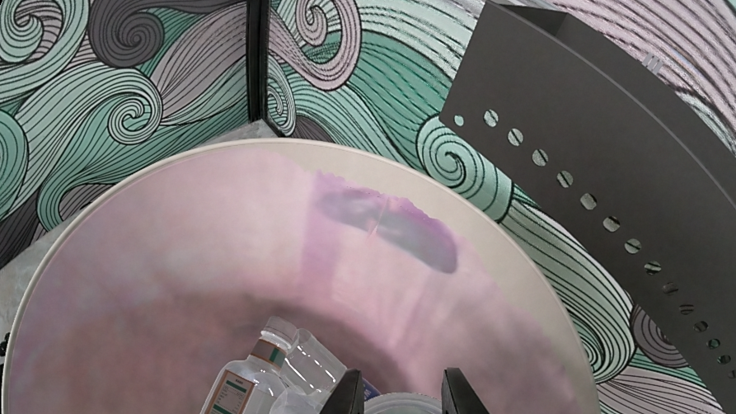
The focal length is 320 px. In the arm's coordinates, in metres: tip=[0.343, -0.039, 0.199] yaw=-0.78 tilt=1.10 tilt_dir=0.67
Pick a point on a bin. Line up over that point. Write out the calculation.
Bin: at (433, 202)
Where the gripper would land: (346, 409)
Error right in the picture ≈ 0.022 m
Error up in the picture ≈ 0.090 m
Picture right, in the arm's axes = (cos(yaw), sin(yaw)) = (cos(-0.78), sin(-0.78)) = (0.711, -0.703)
Picture up, in the arm's axes = (-sin(yaw), cos(yaw)) = (0.703, 0.711)
Move = error right × picture right + error up × picture up = 0.022 × (0.711, -0.703) + 0.090 × (0.703, 0.711) = (0.079, 0.049) m
Target = tip + move = (0.343, -0.039) + (0.079, 0.049) = (0.422, 0.010) m
Length of the move = √(0.079² + 0.049²) = 0.093 m
Lined up before moving (within 0.02 m)? 0.093 ≥ 0.02, so no
